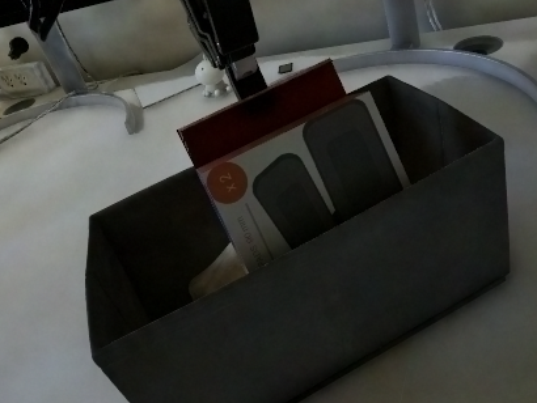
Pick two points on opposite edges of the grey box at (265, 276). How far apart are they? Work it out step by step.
True size ≈ 28.1 cm
Opposite edges: (94, 362), (504, 158)
Apparent size = √((504 − 94)² + (362 − 158)²) = 458 px
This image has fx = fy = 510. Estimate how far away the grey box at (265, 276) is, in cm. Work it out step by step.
Distance = focal length × true size / apparent size = 510 × 28.1 / 458 = 31.3 cm
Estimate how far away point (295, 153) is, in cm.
33.4
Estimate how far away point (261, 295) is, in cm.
30.6
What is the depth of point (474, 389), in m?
0.339
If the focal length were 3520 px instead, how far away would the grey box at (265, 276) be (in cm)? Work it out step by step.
Distance = focal length × true size / apparent size = 3520 × 28.1 / 458 = 216.0 cm
